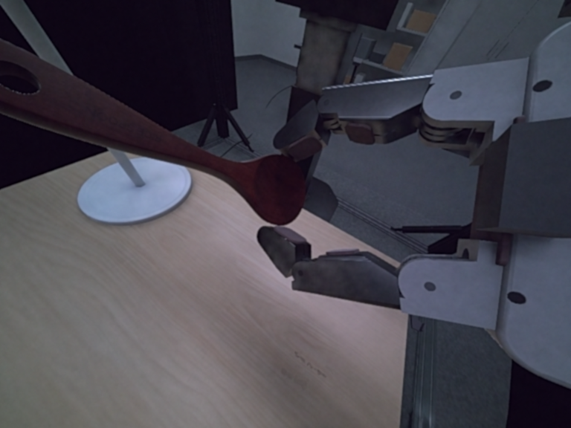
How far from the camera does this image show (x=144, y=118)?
0.268 feet

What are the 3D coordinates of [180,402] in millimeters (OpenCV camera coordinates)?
(-129, 232, 203)

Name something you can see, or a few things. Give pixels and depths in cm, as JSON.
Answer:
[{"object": "brown wooden utensil", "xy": [274, 177], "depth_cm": 17.5}, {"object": "white utensil stand", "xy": [105, 200], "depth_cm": 34.1}]

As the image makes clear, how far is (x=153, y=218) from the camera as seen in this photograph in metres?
0.34

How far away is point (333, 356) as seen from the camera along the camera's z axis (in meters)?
0.25

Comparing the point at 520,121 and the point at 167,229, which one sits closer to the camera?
the point at 520,121

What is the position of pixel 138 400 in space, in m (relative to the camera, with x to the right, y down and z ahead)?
(-0.177, 0.225, 0.199)

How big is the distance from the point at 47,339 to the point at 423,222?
6.103ft

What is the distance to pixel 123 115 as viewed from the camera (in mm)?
76

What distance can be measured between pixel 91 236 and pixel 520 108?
0.53 metres

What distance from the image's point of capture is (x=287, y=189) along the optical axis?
0.640 ft

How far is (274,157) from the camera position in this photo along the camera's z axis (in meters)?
0.16

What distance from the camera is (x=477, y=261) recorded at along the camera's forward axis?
81 millimetres

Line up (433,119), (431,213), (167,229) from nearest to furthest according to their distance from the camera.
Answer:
(433,119), (167,229), (431,213)

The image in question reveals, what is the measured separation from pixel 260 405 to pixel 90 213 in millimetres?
435

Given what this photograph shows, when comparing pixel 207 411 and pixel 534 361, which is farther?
pixel 207 411

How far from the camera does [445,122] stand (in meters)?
0.10

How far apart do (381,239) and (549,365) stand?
127.6 centimetres
